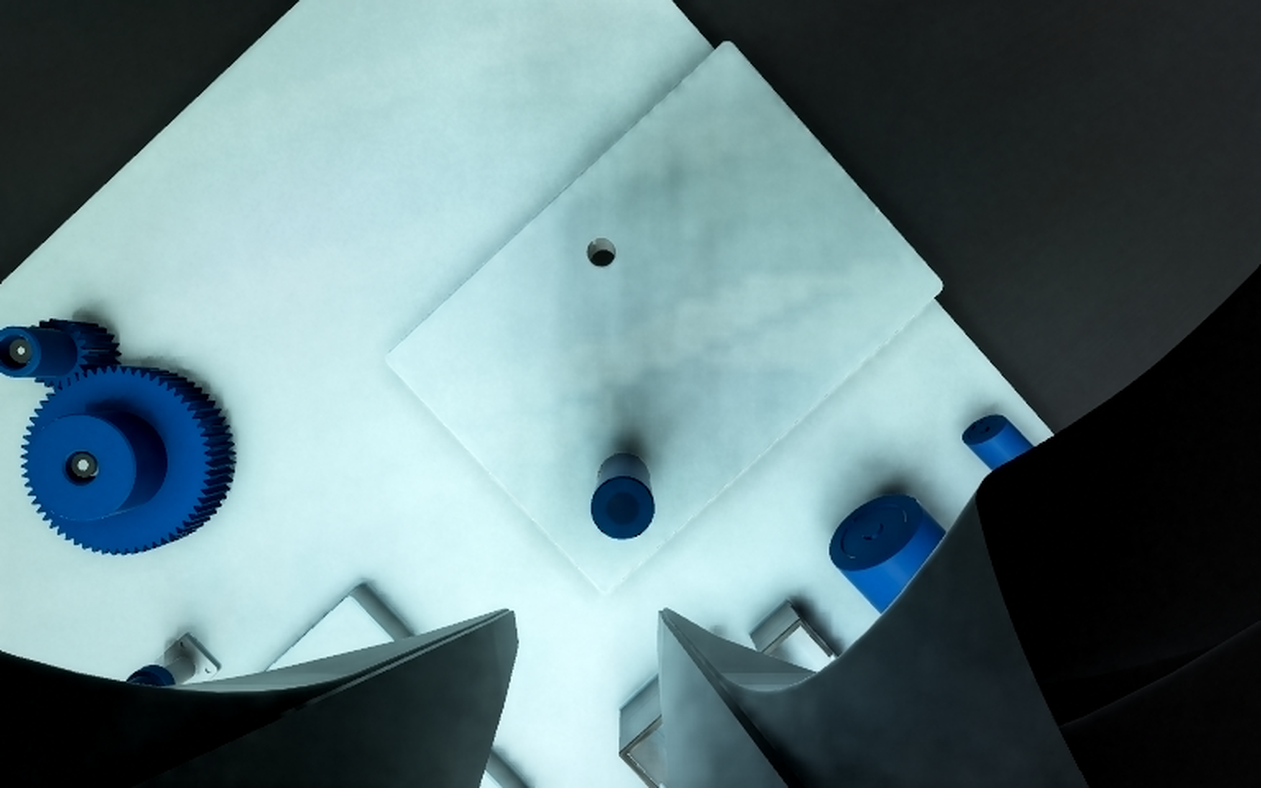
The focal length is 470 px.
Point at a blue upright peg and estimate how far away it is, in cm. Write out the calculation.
Location: (618, 506)
Endpoints: (593, 496), (653, 496)
Span in the image = 653 - 593 = 60 px
Real span ≈ 1.5 cm
Depth = focal length * real span / span in the image = 470 * 1.5 / 60 = 11.8 cm
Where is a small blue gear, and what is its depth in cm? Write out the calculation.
Location: (71, 343)
Endpoints: (60, 320), (60, 387)
Span in the image = 387 - 320 = 67 px
Real span ≈ 2.2 cm
Depth = focal length * real span / span in the image = 470 * 2.2 / 67 = 15.4 cm
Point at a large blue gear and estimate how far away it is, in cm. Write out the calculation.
Location: (143, 427)
Endpoints: (128, 366), (128, 553)
Span in the image = 553 - 366 = 187 px
Real span ≈ 6.2 cm
Depth = focal length * real span / span in the image = 470 * 6.2 / 187 = 15.6 cm
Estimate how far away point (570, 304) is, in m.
0.15
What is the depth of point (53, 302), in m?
0.16
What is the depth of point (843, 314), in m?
0.15
